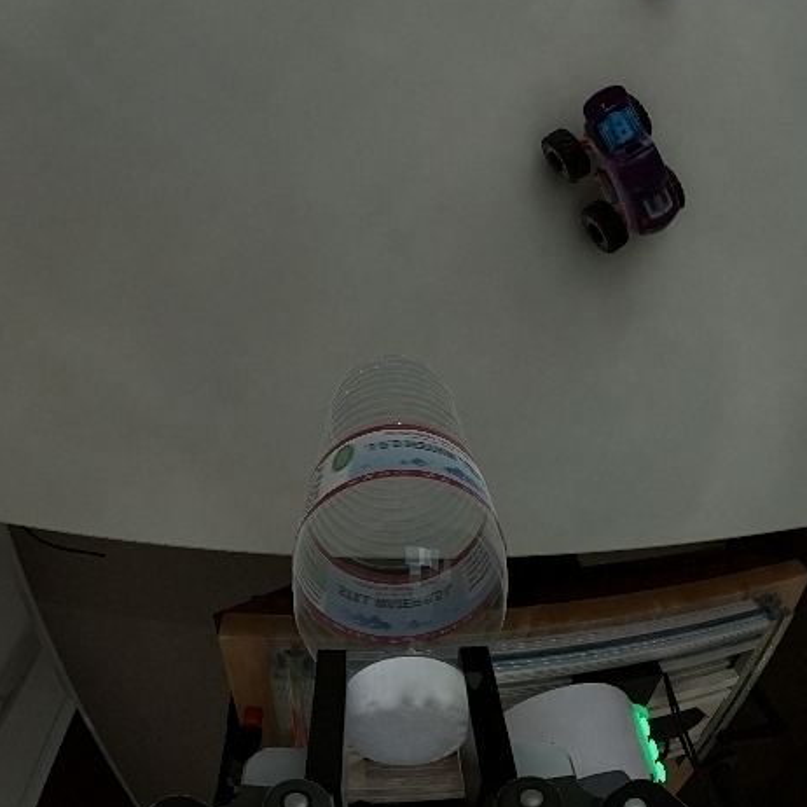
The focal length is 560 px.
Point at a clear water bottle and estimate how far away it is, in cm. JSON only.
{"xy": [395, 552], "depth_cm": 12.3}
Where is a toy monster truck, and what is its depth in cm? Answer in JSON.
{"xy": [610, 128], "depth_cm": 21.2}
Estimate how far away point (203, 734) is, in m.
1.537
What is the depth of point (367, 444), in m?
0.171
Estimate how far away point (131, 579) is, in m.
1.278
